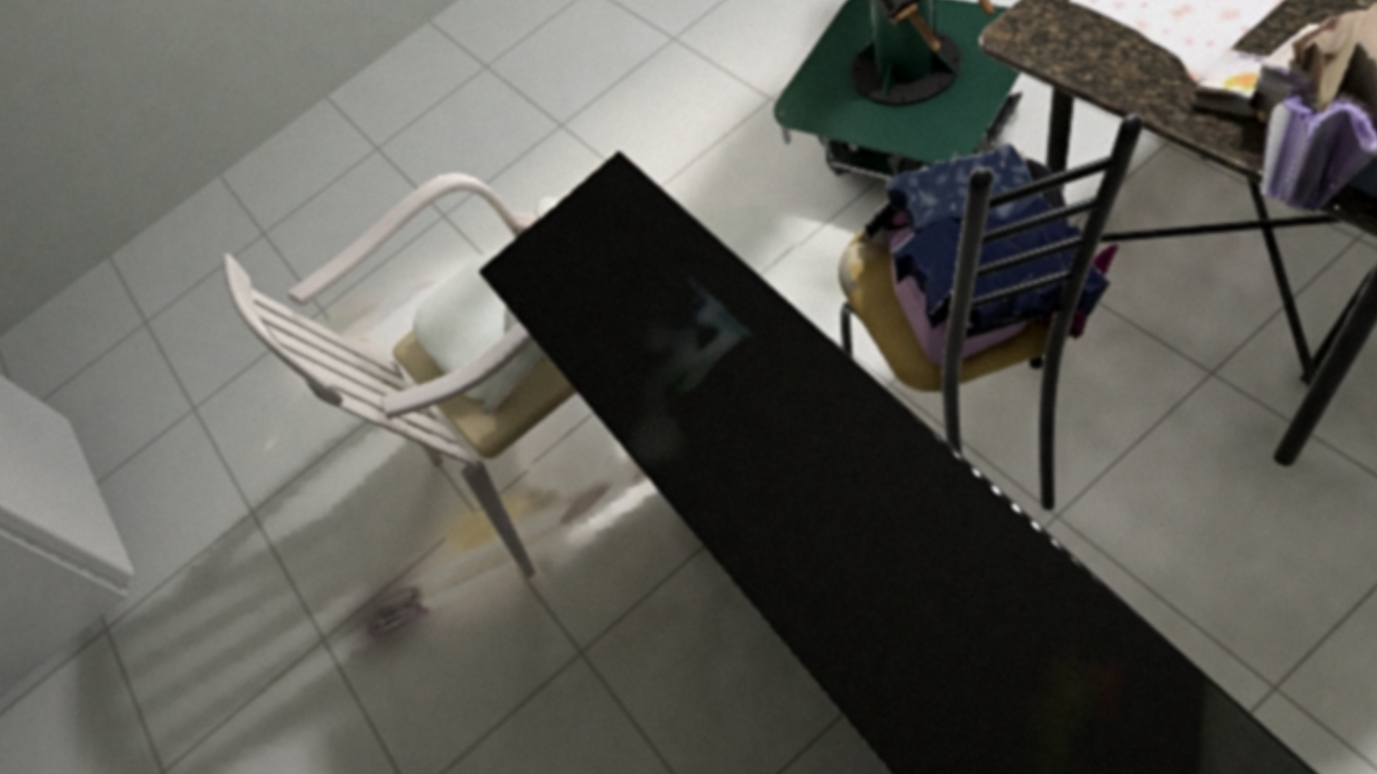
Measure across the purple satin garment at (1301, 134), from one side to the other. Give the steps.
Real size ≈ 13.4 cm
Edge pixels: (1274, 107), (1347, 181)
Apparent size = √((1347 − 1274)² + (181 − 107)²) = 104 px
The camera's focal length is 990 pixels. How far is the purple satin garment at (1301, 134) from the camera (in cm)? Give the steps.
Distance = focal length × real size / apparent size = 990 × 13.4 / 104 = 127.6 cm
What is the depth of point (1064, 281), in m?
1.392
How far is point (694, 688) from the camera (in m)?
1.967
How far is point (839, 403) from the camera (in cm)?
119.0
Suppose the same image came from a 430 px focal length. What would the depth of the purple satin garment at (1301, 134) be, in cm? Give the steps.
Distance = focal length × real size / apparent size = 430 × 13.4 / 104 = 55.4 cm
